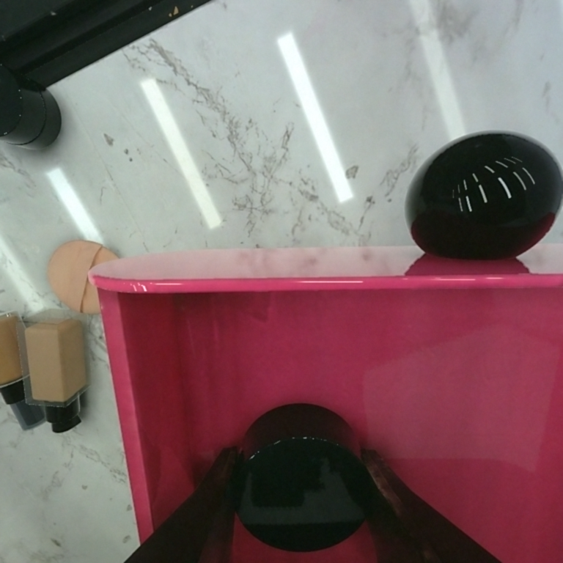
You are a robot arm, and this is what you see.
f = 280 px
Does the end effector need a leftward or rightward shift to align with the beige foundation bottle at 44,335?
left
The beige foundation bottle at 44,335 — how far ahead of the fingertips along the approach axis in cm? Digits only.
10.1
